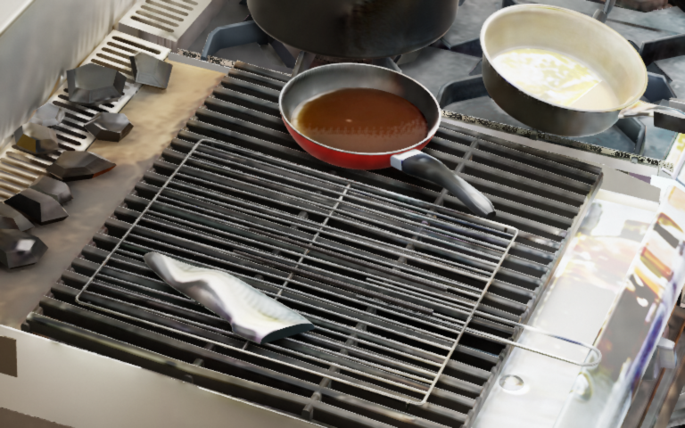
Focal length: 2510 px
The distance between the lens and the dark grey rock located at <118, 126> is 9.4 feet.
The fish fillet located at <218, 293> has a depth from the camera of 8.4 feet.
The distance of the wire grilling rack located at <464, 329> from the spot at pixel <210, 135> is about 1.5 feet.
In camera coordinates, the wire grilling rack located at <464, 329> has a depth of 8.5 feet.
